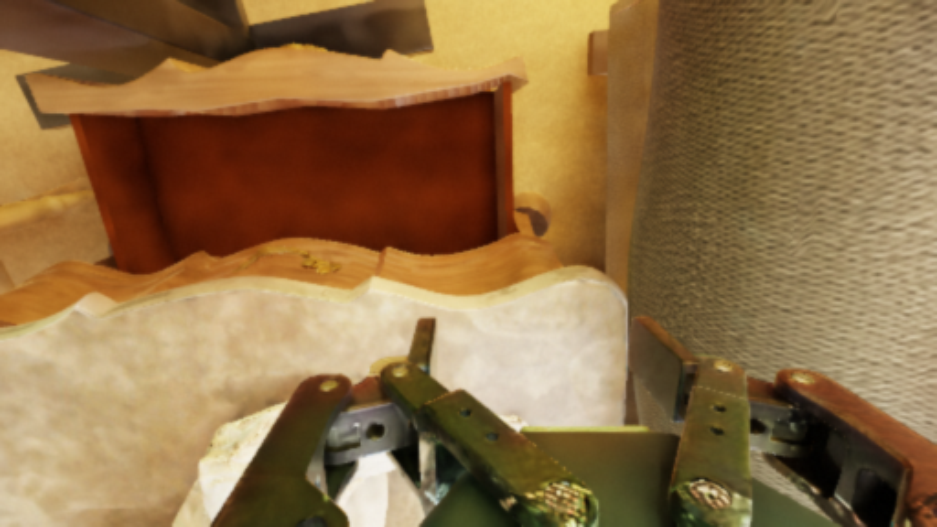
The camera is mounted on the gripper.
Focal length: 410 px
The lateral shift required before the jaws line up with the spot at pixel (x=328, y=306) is 4.5 in left.
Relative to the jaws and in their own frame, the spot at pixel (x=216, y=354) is 7.5 in left, 2.3 in down and 3.7 in forward.
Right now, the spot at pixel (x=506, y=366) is 4.9 in from the gripper tips.
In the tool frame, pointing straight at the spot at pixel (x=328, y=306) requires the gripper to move down.
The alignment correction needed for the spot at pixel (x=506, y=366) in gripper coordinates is 0.2 in right and 3.0 in down.
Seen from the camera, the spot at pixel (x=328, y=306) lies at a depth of 10.4 in.
